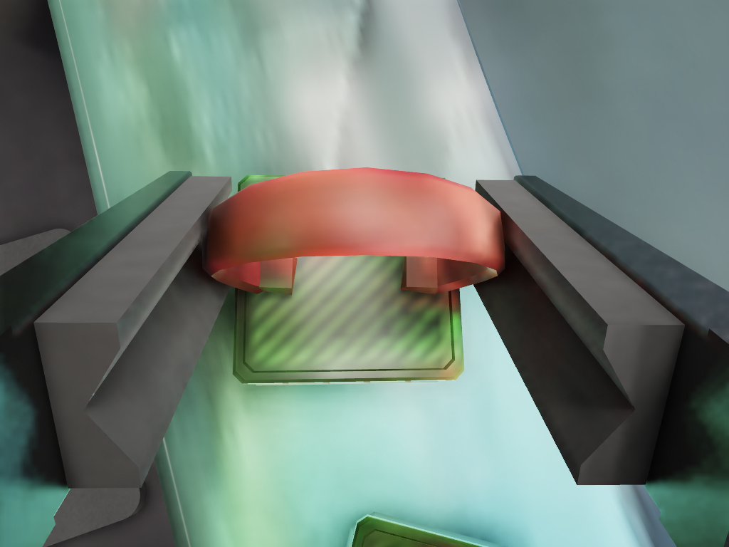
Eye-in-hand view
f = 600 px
Measured in 3D, the distance from the surface at 684,66 to the green square block located at 371,291 is 11.5 centimetres.
The estimated depth of the surface at 515,511 from the camera is 13.3 centimetres.
The real-world distance between the surface at 50,75 and the surface at 653,257 is approximately 108.8 centimetres.
The estimated distance from the surface at 515,511 to the surface at 703,167 is 10.1 centimetres.
The green square block located at 371,291 has a depth from the camera of 11.7 centimetres.
